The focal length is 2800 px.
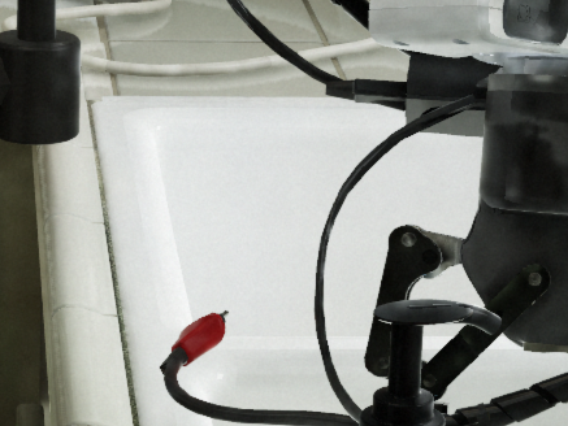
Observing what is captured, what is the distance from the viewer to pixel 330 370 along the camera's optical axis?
101.2 centimetres

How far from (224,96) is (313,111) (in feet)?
0.196

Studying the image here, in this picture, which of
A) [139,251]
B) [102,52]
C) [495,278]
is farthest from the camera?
[102,52]

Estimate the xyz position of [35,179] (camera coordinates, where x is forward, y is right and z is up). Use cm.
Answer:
(173.2, -15.4, 2.1)

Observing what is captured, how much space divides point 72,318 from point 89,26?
2.081 ft

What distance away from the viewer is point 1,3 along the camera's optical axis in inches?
80.35

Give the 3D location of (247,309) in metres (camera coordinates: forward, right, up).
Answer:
(1.805, -0.023, -0.062)

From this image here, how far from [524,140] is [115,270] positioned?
0.468 metres

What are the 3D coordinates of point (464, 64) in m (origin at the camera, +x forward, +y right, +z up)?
(1.138, 0.073, 0.060)

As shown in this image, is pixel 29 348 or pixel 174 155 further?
pixel 29 348

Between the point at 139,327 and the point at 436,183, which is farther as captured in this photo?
the point at 436,183

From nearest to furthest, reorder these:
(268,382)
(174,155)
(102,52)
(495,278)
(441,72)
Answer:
(495,278)
(441,72)
(268,382)
(174,155)
(102,52)

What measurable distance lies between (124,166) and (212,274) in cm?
17.0

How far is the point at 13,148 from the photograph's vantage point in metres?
1.930

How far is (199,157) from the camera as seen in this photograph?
1.772 meters

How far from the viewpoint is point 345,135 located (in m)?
1.778

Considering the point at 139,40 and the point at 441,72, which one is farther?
the point at 139,40

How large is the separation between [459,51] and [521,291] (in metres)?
0.094

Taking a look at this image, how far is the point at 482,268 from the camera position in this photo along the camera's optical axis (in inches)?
41.77

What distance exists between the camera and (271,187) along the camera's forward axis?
1.783 m

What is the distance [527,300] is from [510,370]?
308 millimetres

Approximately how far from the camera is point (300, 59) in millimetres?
1163

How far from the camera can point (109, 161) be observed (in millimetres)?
1656
